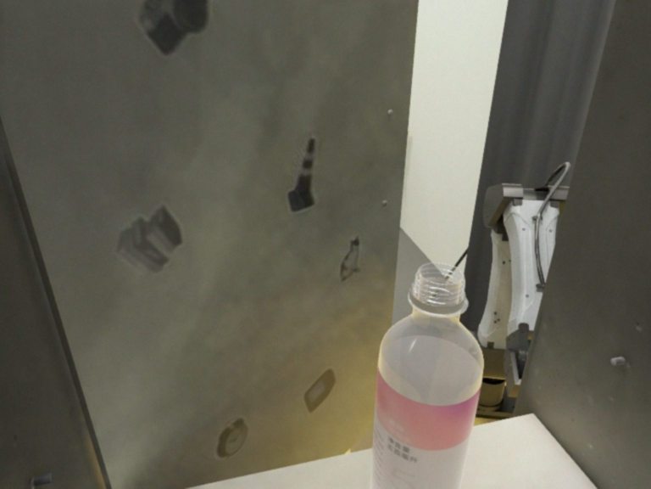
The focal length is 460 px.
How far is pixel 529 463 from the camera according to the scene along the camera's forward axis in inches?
14.58

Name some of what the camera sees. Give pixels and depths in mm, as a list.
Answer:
- clear bottle [411,380]: 251 mm

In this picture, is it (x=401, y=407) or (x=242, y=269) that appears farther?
(x=242, y=269)

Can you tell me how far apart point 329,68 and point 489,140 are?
5.580 feet

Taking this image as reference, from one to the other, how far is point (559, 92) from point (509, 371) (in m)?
1.37

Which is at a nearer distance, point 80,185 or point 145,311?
point 80,185

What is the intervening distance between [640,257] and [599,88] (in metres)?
0.12

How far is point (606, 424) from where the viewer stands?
13.24 inches

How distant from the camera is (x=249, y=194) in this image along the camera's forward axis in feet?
1.15

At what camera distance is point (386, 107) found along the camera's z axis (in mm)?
446

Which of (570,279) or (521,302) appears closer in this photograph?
(570,279)

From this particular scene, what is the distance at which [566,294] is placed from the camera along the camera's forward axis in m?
0.36

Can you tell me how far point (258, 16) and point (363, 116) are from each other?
0.14 metres

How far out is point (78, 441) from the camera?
1.005ft

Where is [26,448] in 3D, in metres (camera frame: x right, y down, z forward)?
(-0.150, 0.102, 0.231)

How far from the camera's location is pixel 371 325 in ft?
1.83

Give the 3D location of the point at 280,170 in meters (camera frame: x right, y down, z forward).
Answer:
(-0.036, -0.059, 0.365)

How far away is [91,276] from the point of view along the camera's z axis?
0.28 metres
